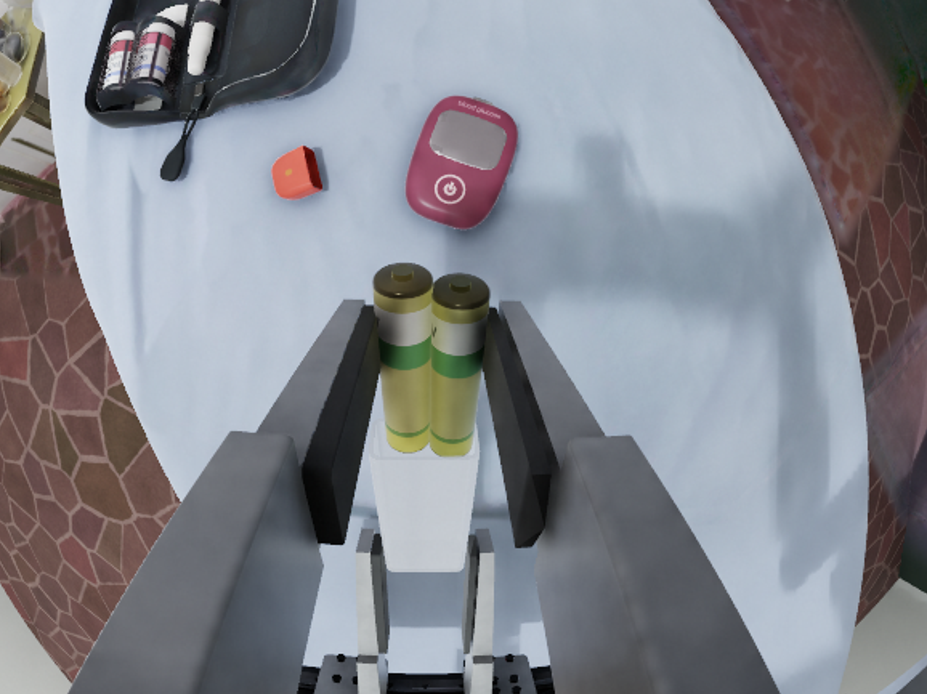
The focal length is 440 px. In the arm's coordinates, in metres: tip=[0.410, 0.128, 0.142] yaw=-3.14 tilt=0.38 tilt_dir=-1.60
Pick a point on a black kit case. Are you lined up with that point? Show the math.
Black kit case: pixel (278, 52)
Where the gripper would land: (427, 316)
Gap right in the image ~ -0.098 m
Gap up in the image ~ 0.170 m
Image right, in the arm's axes = (cos(yaw), sin(yaw)) = (cos(-3.14), sin(-3.14)) = (-1.000, -0.002)
Image up, in the arm's axes = (-sin(yaw), cos(yaw)) = (0.002, -1.000)
Move = gap right * image right + gap up * image up = -0.098 * (-1.000, -0.002) + 0.170 * (0.002, -1.000) = (0.098, -0.170) m
New position = tip + move = (0.410, 0.128) + (0.098, -0.170) = (0.508, -0.042) m
Length of the move = sqrt(0.098**2 + (-0.170)**2) = 0.196 m
Lined up (within 0.02 m)? 0.196 >= 0.02, so no
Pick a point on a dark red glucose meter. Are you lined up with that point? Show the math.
Dark red glucose meter: pixel (438, 170)
Where the gripper would land: (427, 316)
Gap right in the image ~ 0.005 m
Gap up in the image ~ 0.081 m
Image right, in the arm's axes = (cos(yaw), sin(yaw)) = (cos(-3.14), sin(-3.14)) = (-1.000, -0.002)
Image up, in the arm's axes = (-sin(yaw), cos(yaw)) = (0.002, -1.000)
Move = gap right * image right + gap up * image up = 0.005 * (-1.000, -0.002) + 0.081 * (0.002, -1.000) = (-0.005, -0.081) m
New position = tip + move = (0.410, 0.128) + (-0.005, -0.081) = (0.405, 0.047) m
Length of the move = sqrt((-0.005)**2 + (-0.081)**2) = 0.081 m
Lined up (within 0.02 m)? 0.081 >= 0.02, so no
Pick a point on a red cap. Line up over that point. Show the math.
Red cap: pixel (302, 172)
Where the gripper would land: (427, 316)
Gap right in the image ~ -0.072 m
Gap up in the image ~ 0.081 m
Image right, in the arm's axes = (cos(yaw), sin(yaw)) = (cos(-3.14), sin(-3.14)) = (-1.000, -0.002)
Image up, in the arm's axes = (-sin(yaw), cos(yaw)) = (0.002, -1.000)
Move = gap right * image right + gap up * image up = -0.072 * (-1.000, -0.002) + 0.081 * (0.002, -1.000) = (0.072, -0.081) m
New position = tip + move = (0.410, 0.128) + (0.072, -0.081) = (0.482, 0.047) m
Length of the move = sqrt(0.072**2 + (-0.081)**2) = 0.108 m
Already lined up (within 0.02 m)? 0.108 >= 0.02, so no
